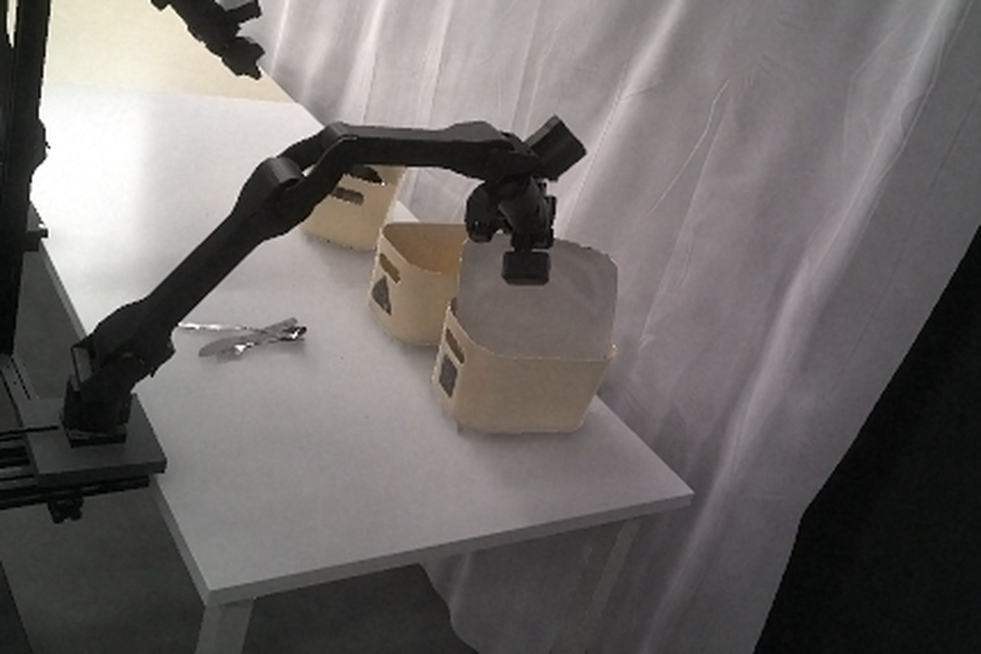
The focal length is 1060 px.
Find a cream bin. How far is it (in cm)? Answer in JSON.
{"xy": [479, 376], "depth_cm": 151.0}
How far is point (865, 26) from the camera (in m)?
1.448
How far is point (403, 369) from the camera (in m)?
1.663
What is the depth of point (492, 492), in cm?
144.8
